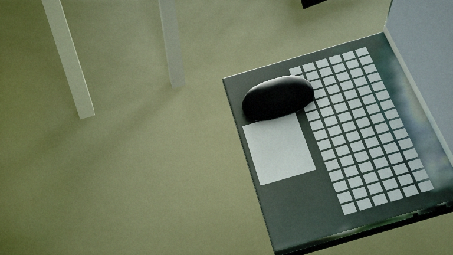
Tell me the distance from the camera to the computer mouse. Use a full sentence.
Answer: Looking through the camera, the computer mouse is about 1.3 m away.
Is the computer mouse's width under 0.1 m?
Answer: Yes
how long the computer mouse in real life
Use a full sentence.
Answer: The longest side of the computer mouse is approximately 0.1 m.
